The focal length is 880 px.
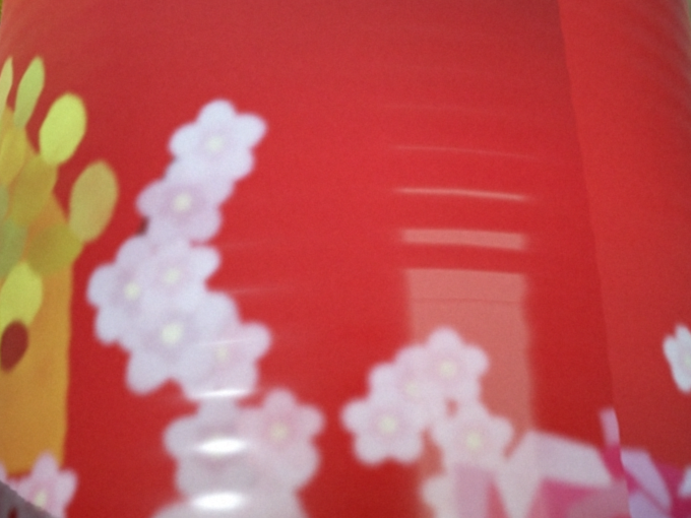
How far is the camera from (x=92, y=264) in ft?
0.278

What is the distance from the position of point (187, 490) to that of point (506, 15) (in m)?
0.056

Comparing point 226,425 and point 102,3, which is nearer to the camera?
point 226,425

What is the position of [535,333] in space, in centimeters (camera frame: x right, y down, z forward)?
(1.7, 0.7, 7.8)

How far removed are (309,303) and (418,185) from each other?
1.5 centimetres

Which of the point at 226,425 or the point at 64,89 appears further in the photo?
the point at 64,89

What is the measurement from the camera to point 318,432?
0.073 meters

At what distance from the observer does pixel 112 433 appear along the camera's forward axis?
0.254 ft

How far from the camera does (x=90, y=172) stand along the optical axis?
0.090 metres

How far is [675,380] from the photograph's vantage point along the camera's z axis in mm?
84

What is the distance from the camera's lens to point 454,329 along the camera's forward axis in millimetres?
76

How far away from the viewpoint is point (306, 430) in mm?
73

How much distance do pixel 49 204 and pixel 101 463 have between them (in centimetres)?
3.0

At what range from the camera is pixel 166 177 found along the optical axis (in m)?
0.085

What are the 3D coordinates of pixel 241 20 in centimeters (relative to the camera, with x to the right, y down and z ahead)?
(-1.0, -2.4, 8.8)

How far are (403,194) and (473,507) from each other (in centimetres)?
2.8

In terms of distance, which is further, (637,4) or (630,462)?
(637,4)

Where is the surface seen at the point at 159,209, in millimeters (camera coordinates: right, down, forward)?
(-18, -5, 83)

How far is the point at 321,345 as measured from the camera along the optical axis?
7.5cm

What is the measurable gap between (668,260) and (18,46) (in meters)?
0.080
